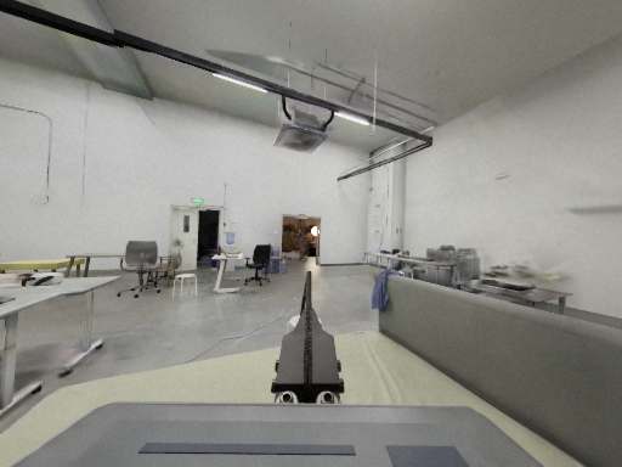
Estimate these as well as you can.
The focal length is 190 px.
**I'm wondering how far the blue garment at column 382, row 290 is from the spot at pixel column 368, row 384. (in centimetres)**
70.0 cm

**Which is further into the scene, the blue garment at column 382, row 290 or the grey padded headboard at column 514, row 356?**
The blue garment

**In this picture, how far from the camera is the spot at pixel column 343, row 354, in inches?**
52.0 in

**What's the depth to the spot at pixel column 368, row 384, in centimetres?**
105.1 cm

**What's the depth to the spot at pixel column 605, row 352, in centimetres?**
66.1 cm

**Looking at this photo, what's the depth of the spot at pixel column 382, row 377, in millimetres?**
1110 mm

